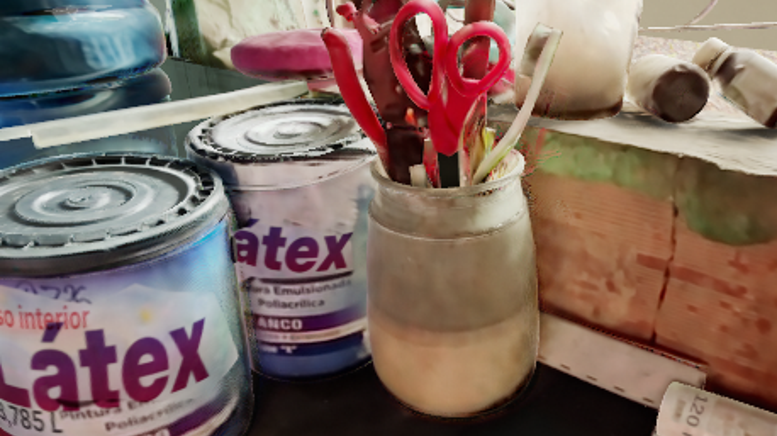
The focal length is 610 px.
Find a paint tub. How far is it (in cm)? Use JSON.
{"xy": [167, 341], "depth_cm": 37.8}
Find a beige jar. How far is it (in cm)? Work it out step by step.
Location: (455, 362)
Edge pixels: (366, 278), (537, 278)
Size in pixels = 537 - 366 = 171 px
Actual size ≈ 12.5 cm
Distance = focal length × actual size / size in pixels = 610 × 12.5 / 171 = 44.6 cm
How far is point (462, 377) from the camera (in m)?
0.45
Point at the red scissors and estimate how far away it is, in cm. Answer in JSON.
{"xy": [447, 114], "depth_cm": 36.8}
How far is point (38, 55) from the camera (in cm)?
44.7
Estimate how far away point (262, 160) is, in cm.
44.3
